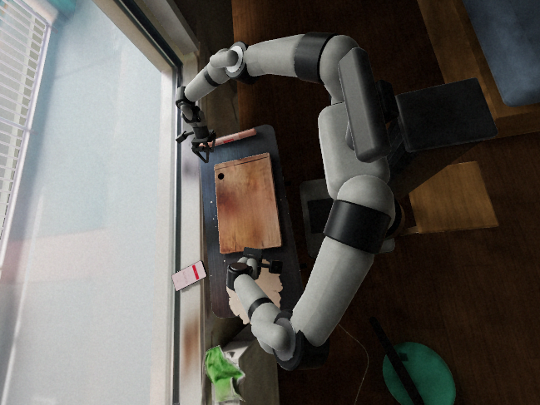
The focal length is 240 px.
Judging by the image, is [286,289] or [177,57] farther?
[177,57]

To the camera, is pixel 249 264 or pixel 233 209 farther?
pixel 233 209

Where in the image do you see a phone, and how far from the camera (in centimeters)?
[190, 279], 100.7 centimeters

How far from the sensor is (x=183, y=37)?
119.1cm

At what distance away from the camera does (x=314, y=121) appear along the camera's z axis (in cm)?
176.8

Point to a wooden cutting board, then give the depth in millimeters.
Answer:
(239,216), 999 millimeters

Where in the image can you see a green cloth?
(225, 381)

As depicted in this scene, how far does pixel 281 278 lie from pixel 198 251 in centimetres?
38.1

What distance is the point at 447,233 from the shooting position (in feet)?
4.75

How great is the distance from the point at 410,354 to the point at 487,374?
0.37 m

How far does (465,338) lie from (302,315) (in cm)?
146.4

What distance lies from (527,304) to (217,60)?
1851 mm

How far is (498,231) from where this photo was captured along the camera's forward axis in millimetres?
1396

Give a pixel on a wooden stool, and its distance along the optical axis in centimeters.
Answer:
[446,195], 111.5 centimeters

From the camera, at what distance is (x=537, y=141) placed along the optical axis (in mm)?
1436

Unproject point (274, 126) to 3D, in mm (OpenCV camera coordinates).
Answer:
(27, -594, 1837)

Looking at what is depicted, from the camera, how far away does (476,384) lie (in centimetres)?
129.6

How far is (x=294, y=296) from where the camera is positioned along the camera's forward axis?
91.0 centimetres

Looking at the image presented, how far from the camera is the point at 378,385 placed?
138.2cm

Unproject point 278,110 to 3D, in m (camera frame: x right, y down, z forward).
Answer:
(0.060, -0.734, 1.857)

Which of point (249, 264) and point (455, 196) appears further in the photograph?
point (455, 196)

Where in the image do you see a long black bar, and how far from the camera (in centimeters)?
[407,385], 126.9 centimeters
